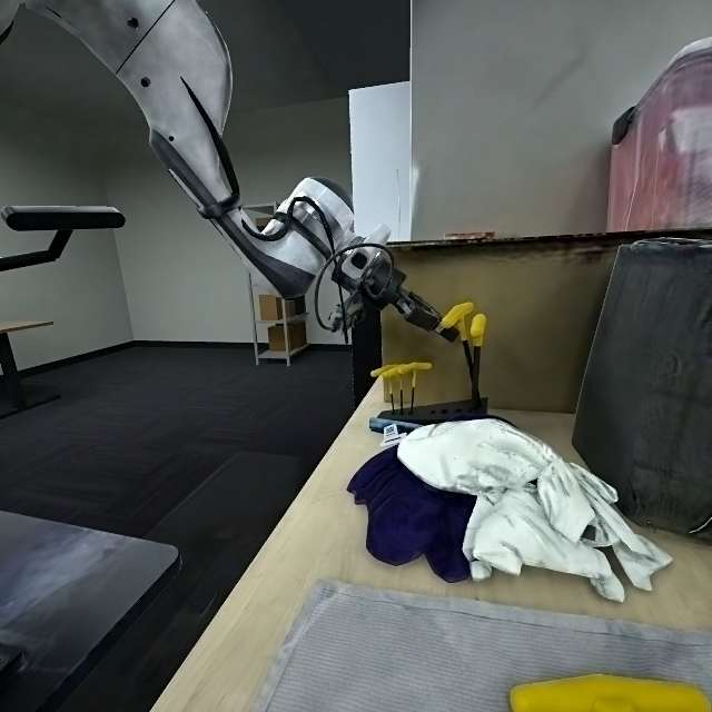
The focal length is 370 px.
| depth at the white cloth at pixel (554, 540) | 34.0 cm |
| depth order the spot at (381, 198) vs the large hex key at pixel (447, 320) - farther | the spot at (381, 198) |
| viewer distance to the spot at (129, 2) | 31.6 cm |
